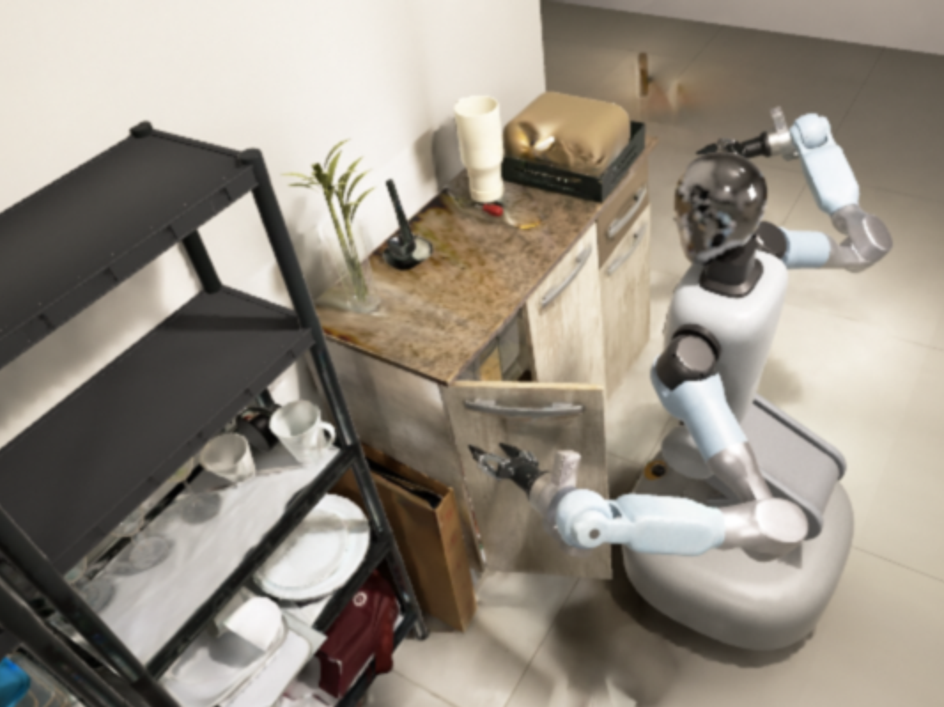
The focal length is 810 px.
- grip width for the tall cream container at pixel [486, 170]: 0.3 ft.
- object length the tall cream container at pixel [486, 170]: 0.8 ft.
